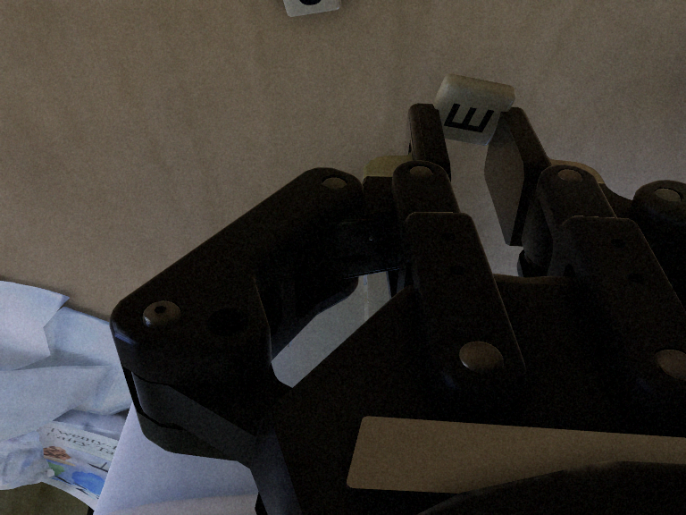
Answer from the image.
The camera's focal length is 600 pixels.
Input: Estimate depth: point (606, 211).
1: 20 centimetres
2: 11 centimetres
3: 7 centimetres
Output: 2
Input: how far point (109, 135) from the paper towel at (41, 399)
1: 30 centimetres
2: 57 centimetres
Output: 1
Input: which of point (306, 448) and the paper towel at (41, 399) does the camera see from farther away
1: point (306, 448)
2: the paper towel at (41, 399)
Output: 2
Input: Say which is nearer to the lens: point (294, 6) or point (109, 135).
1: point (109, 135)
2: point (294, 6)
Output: 2
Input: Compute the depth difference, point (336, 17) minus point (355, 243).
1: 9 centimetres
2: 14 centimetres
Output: 1
